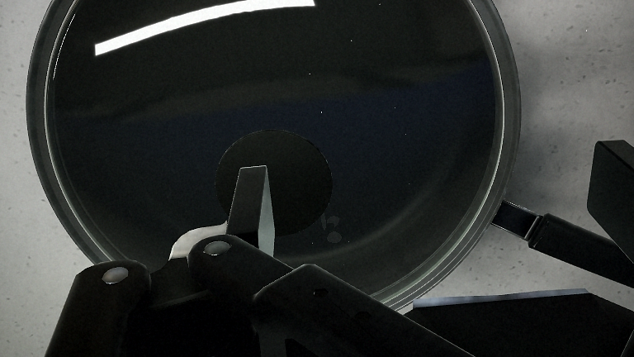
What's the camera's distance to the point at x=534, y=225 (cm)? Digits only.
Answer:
37.0
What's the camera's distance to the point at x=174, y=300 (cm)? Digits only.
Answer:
11.0
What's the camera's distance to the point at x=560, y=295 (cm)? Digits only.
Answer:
10.0
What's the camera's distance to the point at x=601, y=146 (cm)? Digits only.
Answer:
15.2
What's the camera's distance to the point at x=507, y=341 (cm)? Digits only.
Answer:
9.0
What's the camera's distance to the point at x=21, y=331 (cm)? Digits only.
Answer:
47.3
